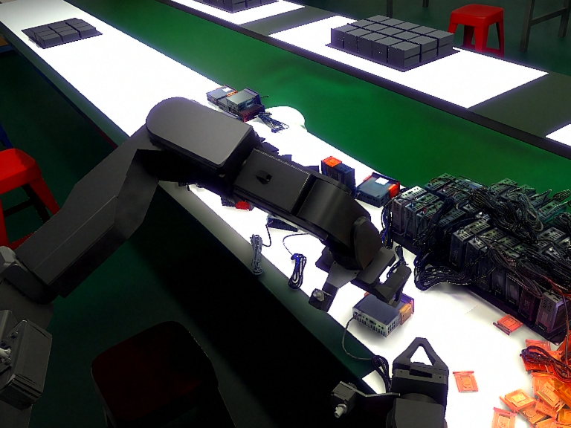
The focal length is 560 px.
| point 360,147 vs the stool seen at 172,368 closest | stool seen at 172,368 |
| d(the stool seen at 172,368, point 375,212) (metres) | 0.60 |
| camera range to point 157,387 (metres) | 1.28 |
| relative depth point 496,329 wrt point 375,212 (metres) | -0.31 |
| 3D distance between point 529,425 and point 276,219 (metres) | 0.63 |
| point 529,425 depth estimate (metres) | 0.79 |
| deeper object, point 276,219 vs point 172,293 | point 172,293 |
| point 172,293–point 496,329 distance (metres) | 1.50 |
